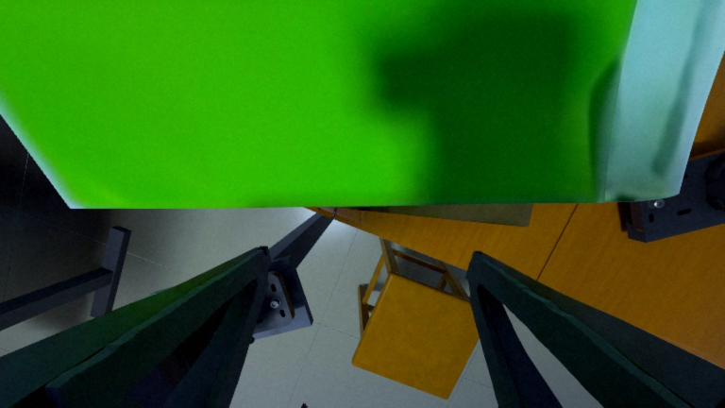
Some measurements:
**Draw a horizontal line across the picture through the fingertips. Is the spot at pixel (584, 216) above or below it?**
In the picture, the spot at pixel (584, 216) is above the fingertips.

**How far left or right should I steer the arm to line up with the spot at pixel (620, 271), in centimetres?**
Looks like 34.1 cm right.

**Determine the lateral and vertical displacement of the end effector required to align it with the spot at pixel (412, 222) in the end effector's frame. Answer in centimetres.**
You'd move 5.8 cm right and 10.0 cm down.

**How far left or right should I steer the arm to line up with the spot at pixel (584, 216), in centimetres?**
Looks like 28.3 cm right.

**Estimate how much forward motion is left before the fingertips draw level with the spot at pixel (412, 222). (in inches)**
6.8 in from the fingertips.

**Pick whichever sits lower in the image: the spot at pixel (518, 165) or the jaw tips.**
In the image, the jaw tips appear lower than the spot at pixel (518, 165).

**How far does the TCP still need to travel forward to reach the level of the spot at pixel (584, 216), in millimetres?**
About 181 mm, forward only.

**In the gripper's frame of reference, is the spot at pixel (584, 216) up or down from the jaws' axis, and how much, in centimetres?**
The gripper should go 9.0 cm down.

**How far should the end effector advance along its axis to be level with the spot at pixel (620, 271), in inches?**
It's 6.0 in.

